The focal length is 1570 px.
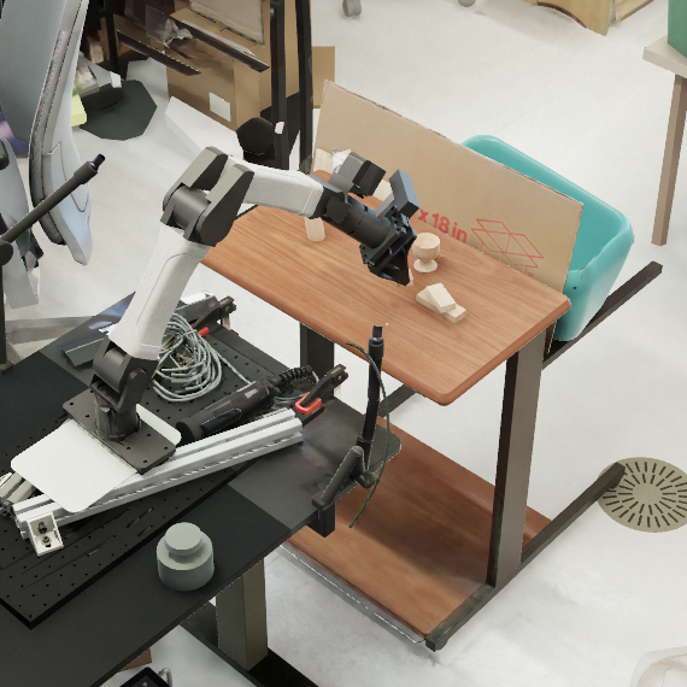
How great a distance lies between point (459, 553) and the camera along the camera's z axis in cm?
320.3

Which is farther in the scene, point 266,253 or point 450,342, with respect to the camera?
point 266,253

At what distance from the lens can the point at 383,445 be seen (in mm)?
2487

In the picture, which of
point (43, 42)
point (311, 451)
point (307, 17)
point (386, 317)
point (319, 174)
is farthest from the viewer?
point (307, 17)

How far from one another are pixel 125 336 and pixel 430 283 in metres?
0.644

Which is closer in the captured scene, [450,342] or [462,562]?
[450,342]

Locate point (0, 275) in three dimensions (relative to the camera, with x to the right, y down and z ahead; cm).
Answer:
(-55.5, -11.0, 253.3)

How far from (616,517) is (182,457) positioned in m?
1.258

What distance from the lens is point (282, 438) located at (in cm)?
246.2

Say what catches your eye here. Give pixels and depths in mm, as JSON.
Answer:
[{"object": "grey-green cylinder", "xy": [176, 555], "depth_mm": 2244}]

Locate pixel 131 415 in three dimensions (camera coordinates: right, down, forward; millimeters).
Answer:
(-320, 108, 2376)

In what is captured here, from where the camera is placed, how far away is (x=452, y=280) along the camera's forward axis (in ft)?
9.030

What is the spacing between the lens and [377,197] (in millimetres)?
2962

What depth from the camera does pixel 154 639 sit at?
2201 millimetres

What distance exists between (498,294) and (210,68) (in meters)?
1.863

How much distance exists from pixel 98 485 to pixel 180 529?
17.0 centimetres

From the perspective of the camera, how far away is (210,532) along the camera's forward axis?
2.345m

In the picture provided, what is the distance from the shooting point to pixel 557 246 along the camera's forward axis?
106.93 inches
